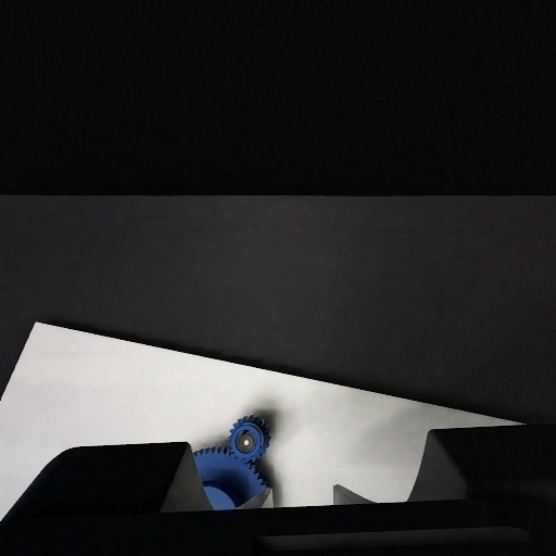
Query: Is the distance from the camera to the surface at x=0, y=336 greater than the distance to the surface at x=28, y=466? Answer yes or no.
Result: Yes.
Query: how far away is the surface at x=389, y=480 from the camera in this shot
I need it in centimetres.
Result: 17.5 cm.
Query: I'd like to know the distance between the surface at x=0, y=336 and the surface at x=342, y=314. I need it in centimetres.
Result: 22.7 cm.
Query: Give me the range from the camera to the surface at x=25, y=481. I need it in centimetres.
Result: 18.4 cm.
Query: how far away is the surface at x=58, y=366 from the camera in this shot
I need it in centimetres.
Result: 20.5 cm.
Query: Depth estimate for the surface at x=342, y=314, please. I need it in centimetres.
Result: 21.4 cm.
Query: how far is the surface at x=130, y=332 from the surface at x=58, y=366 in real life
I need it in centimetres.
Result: 4.5 cm.
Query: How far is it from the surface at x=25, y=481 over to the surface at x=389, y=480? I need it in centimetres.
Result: 20.0 cm.
